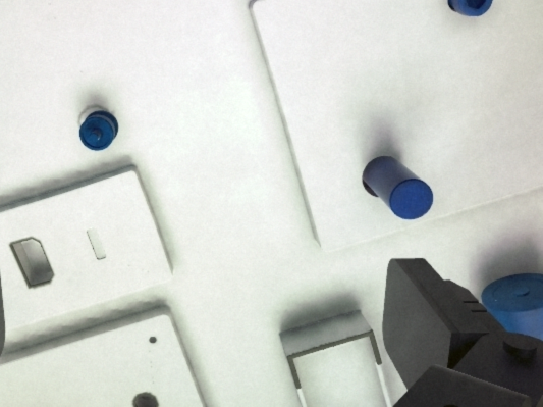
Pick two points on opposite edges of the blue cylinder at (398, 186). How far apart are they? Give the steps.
True size ≈ 1.5 cm
Endpoints: (383, 201), (413, 172)
Size in the image = √((413 - 383)² + (201 - 172)²) = 42 px
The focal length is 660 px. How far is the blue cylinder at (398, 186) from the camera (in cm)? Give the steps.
Distance = focal length × true size / size in the image = 660 × 1.5 / 42 = 23.6 cm
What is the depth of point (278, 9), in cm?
24.9
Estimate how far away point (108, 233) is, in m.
0.277
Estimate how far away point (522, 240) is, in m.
0.294
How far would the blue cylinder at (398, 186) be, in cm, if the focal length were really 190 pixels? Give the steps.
Distance = focal length × true size / size in the image = 190 × 1.5 / 42 = 6.8 cm
